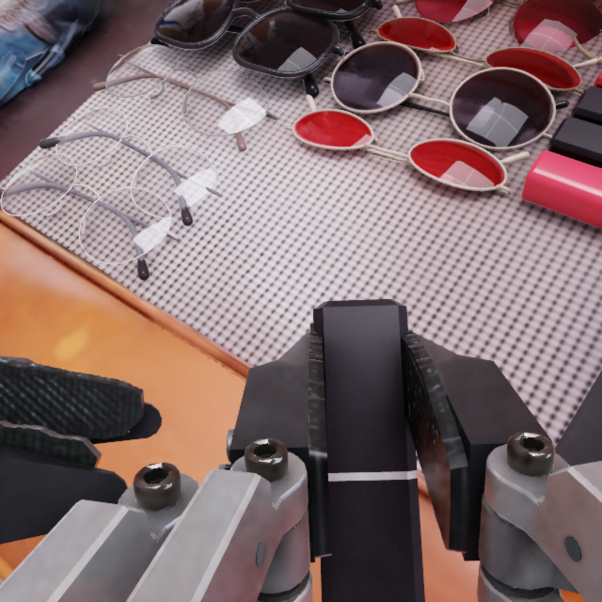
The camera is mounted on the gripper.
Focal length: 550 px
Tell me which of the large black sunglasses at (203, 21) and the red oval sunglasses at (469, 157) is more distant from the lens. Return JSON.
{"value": "large black sunglasses"}

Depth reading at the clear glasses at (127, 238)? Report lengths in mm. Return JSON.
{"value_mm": 298}

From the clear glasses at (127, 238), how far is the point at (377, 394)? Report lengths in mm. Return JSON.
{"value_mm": 218}

